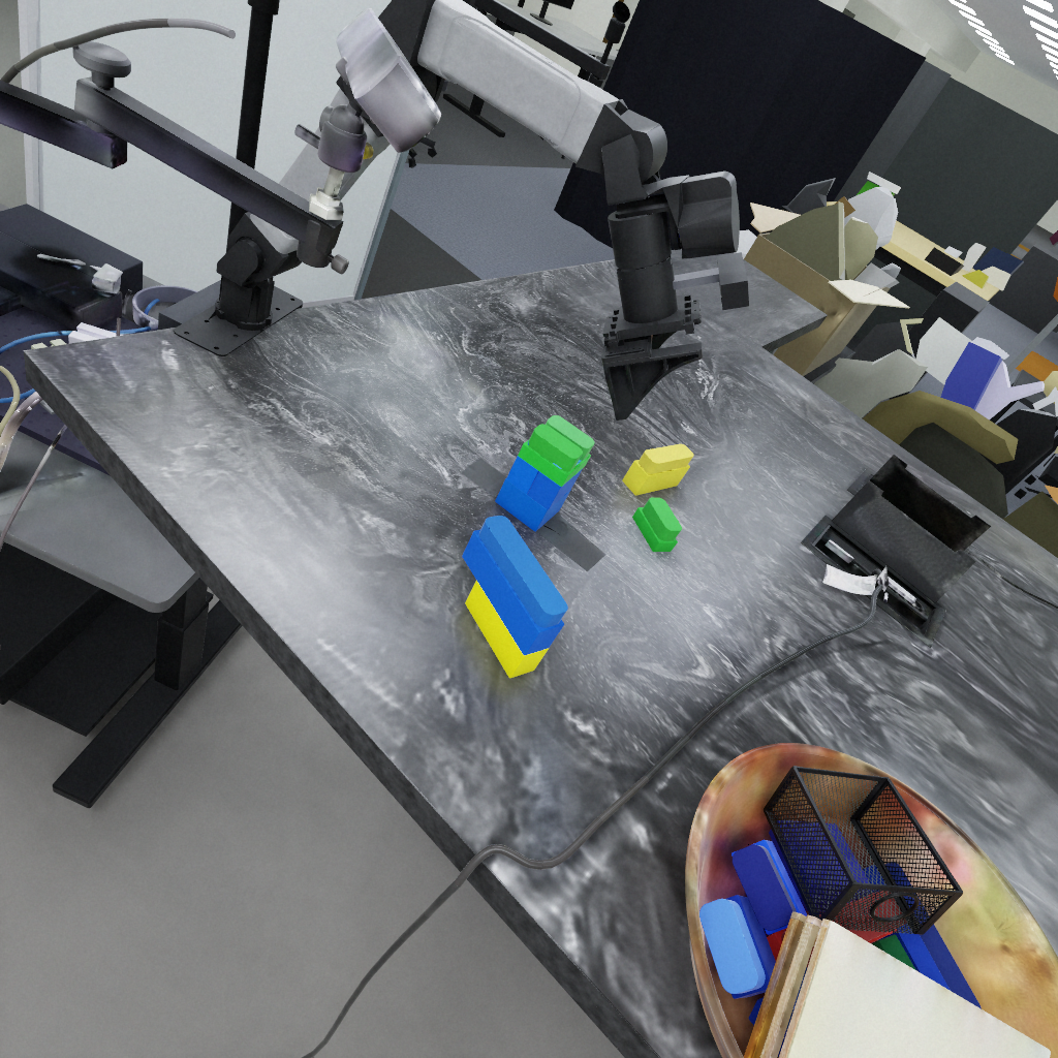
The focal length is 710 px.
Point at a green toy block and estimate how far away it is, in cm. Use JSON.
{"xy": [661, 517], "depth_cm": 91.0}
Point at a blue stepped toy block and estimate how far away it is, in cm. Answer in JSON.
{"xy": [518, 593], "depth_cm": 66.1}
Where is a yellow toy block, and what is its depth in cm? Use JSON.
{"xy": [655, 468], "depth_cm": 96.8}
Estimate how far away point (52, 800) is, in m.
1.332
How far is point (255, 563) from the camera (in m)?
0.671
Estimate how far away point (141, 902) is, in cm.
127.4
